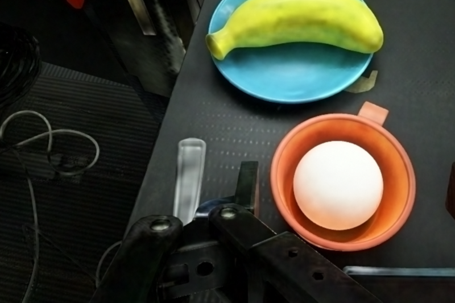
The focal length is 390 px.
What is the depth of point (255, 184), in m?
0.136
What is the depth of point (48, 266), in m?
0.928
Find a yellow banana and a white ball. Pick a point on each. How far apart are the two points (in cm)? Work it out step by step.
Yellow banana: at (318, 13), depth ~ 21.1 cm
White ball: at (341, 176), depth ~ 15.9 cm
Difference in the image plane ~ 8.2 cm
Depth difference = 21.1 - 15.9 = 5.2 cm
Total distance = sqrt(difference in the image plane**2 + depth difference**2) = sqrt(8.2**2 + 5.2**2) = 9.7 cm
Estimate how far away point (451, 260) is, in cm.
18.5
